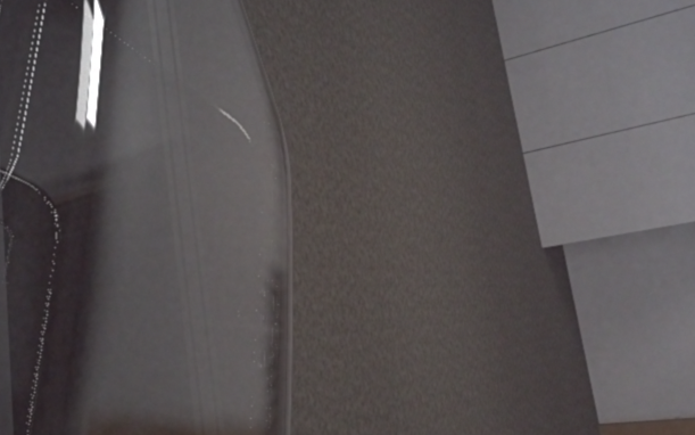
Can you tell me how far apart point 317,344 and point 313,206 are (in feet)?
1.079

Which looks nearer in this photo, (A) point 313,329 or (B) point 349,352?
(A) point 313,329

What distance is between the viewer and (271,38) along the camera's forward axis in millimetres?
1903

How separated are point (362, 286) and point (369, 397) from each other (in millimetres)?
279

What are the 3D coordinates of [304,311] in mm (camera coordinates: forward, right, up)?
(1799, -97, -209)

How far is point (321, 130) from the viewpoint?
6.687ft

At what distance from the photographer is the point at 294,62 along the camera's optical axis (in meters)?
1.980

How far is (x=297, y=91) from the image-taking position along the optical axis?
196.6cm

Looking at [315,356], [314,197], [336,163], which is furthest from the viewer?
[336,163]

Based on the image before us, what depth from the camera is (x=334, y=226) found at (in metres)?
2.004

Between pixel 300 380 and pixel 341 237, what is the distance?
42.8 centimetres

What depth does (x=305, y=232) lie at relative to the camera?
1.869 m

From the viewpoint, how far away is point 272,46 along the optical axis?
1900 mm

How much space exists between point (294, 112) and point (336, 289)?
439 millimetres

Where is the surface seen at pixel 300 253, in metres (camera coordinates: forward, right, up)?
(1.834, -0.106, -0.082)

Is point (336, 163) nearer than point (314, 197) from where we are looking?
No

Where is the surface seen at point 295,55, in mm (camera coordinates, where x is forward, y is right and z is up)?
(1992, -130, 402)

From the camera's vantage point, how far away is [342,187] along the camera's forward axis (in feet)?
6.836

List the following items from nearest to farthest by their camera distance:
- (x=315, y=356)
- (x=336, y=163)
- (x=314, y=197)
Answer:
(x=315, y=356) → (x=314, y=197) → (x=336, y=163)

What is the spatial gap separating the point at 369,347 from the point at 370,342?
0.017 m

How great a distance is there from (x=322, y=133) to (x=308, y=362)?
1.948 ft

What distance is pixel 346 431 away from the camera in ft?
6.108

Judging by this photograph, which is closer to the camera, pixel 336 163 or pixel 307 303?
pixel 307 303
